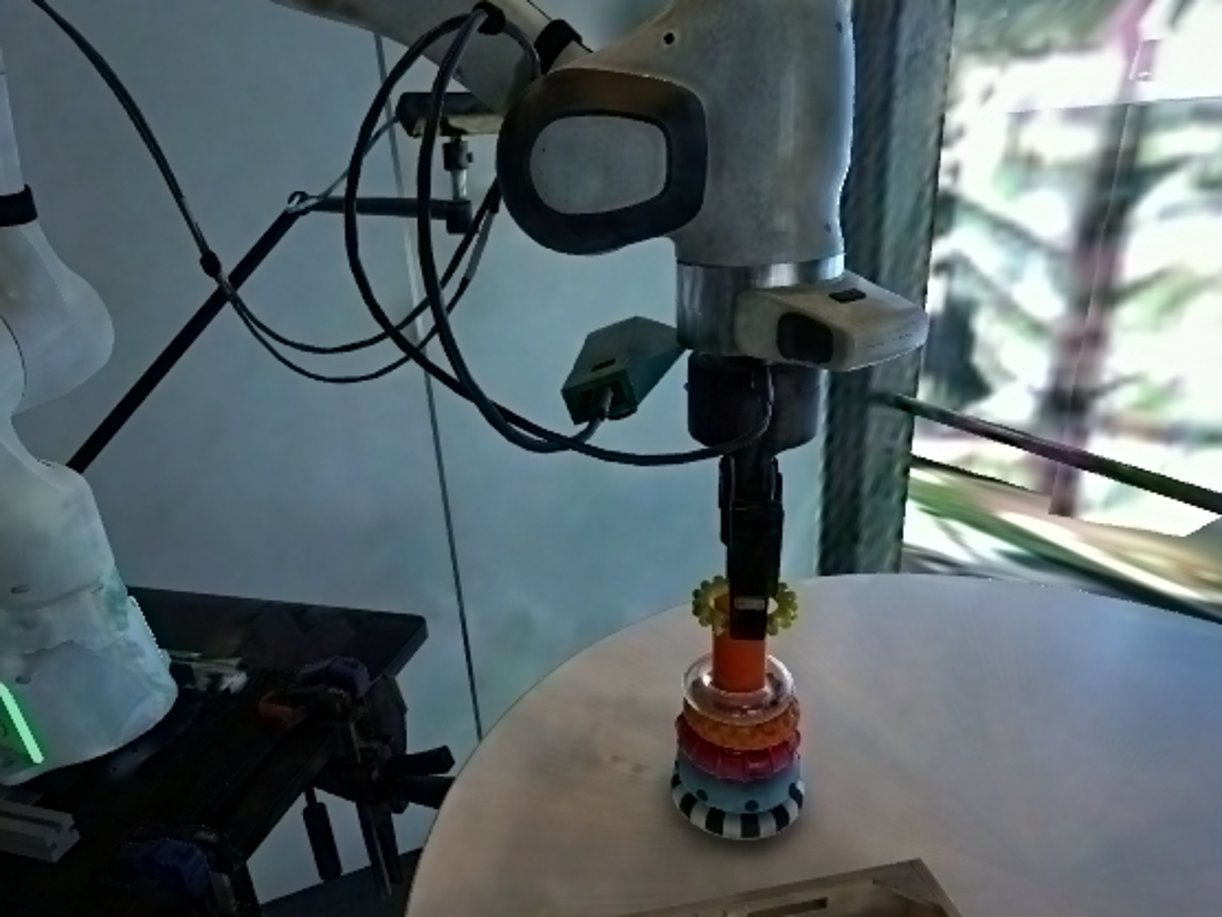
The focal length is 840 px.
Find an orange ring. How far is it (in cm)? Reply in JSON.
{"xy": [781, 724], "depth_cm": 61.8}
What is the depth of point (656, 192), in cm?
40.7
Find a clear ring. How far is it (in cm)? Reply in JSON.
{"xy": [721, 711], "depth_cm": 60.8}
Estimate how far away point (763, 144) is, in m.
0.394
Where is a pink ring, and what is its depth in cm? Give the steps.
Location: (730, 759)
Opposite edges: (677, 740), (793, 758)
Size in pixels = sqrt((793 - 677)**2 + (758 - 740)**2) = 117 px
Physical size ~ 8.7 cm
Depth = focal length * physical size / size in pixels = 840 * 8.7 / 117 = 62.5 cm
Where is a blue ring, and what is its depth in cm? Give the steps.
Location: (711, 788)
Opposite edges: (681, 779), (797, 783)
Size in pixels = sqrt((797 - 681)**2 + (783 - 779)**2) = 116 px
Physical size ~ 8.7 cm
Depth = focal length * physical size / size in pixels = 840 * 8.7 / 116 = 63.0 cm
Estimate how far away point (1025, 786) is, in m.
0.679
